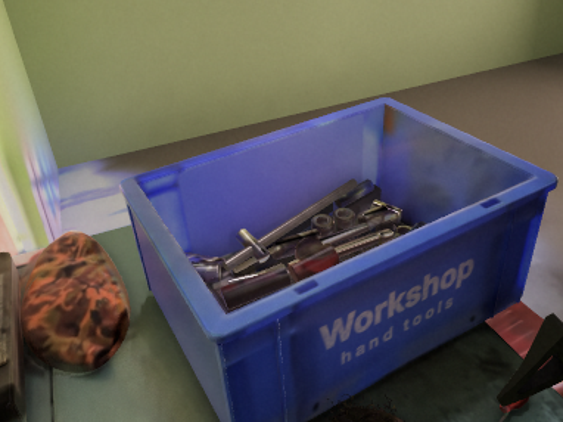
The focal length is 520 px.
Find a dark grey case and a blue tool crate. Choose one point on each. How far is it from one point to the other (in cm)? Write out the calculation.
Dark grey case: at (6, 396), depth ≈ 49.1 cm
Blue tool crate: at (392, 295), depth ≈ 46.6 cm
Offset in the image plane ≈ 37.0 cm
Depth offset = 49.1 - 46.6 = 2.5 cm
Distance = sqrt(offset in the image plane^2 + depth offset^2) = sqrt(37.0^2 + 2.5^2) = 37.1 cm
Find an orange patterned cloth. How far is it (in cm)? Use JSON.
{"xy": [83, 300], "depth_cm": 61.2}
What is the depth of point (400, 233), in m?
0.678
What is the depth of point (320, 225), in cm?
67.7
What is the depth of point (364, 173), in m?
0.730
